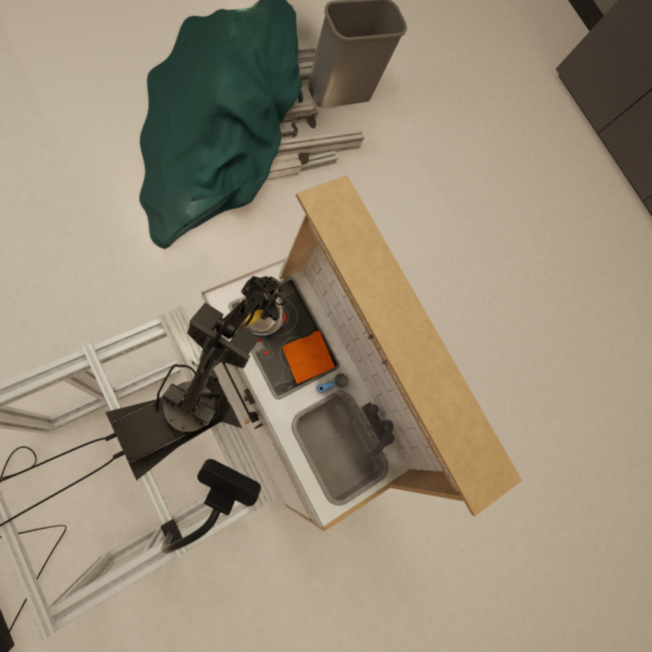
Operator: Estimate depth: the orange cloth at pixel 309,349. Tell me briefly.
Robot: Around 115 centimeters.
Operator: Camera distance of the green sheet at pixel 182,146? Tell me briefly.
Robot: I'd say 168 centimeters.
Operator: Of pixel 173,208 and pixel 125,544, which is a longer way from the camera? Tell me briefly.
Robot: Pixel 173,208 is further.
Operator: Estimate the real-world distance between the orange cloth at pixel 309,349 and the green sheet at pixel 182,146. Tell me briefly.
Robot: Straight line: 103 centimeters.
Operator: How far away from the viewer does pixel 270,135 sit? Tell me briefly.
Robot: I'd estimate 180 centimeters.
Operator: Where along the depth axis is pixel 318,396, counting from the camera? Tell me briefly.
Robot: 114 centimeters.
